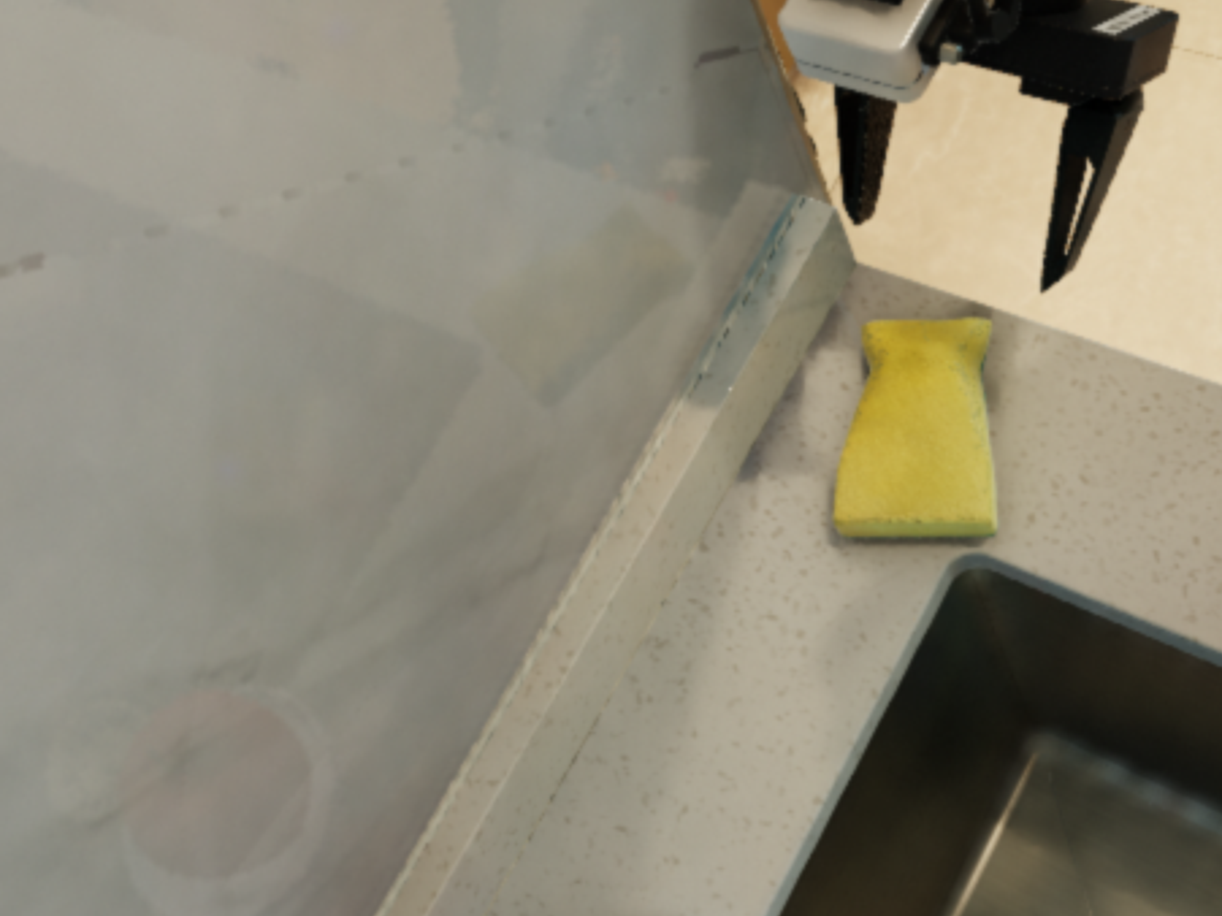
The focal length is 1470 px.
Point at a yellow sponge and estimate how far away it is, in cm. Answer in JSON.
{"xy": [906, 451], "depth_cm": 57.1}
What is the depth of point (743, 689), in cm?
57.8
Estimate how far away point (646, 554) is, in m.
0.575
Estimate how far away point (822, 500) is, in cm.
60.0
